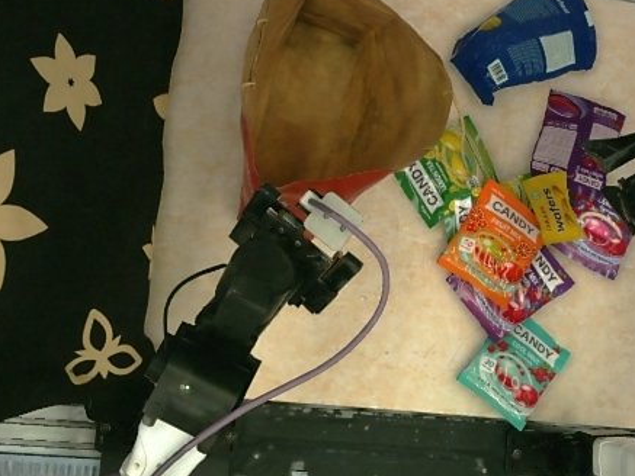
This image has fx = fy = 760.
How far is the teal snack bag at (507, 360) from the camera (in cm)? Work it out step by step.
Physical size ≈ 12.1 cm
Endpoints: (483, 341), (544, 390)
Size in pixels = sqrt((544 - 483)^2 + (390 - 341)^2) = 78 px
Distance from the camera = focal length * physical size / size in pixels = 760 * 12.1 / 78 = 117.9 cm
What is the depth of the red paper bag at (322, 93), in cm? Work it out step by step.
Physical size ≈ 27.3 cm
Endpoints: (239, 92), (456, 97)
Size in pixels = sqrt((456 - 239)^2 + (97 - 92)^2) = 217 px
Distance from the camera = focal length * physical size / size in pixels = 760 * 27.3 / 217 = 95.6 cm
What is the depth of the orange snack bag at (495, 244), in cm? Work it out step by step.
Physical size ≈ 14.9 cm
Endpoints: (472, 282), (521, 203)
Size in pixels = sqrt((521 - 472)^2 + (282 - 203)^2) = 93 px
Distance from the camera = focal length * physical size / size in pixels = 760 * 14.9 / 93 = 121.8 cm
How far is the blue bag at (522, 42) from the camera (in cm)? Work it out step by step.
Physical size ≈ 14.1 cm
Endpoints: (505, 4), (540, 82)
Size in pixels = sqrt((540 - 505)^2 + (82 - 4)^2) = 85 px
Distance from the camera = focal length * physical size / size in pixels = 760 * 14.1 / 85 = 126.1 cm
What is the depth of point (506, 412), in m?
1.163
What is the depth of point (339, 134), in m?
1.156
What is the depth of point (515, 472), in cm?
116.6
